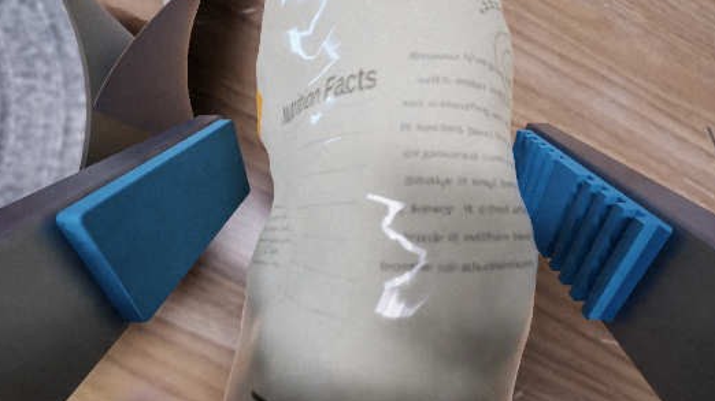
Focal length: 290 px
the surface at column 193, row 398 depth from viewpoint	10 cm
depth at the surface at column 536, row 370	11 cm
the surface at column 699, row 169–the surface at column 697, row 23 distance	7 cm
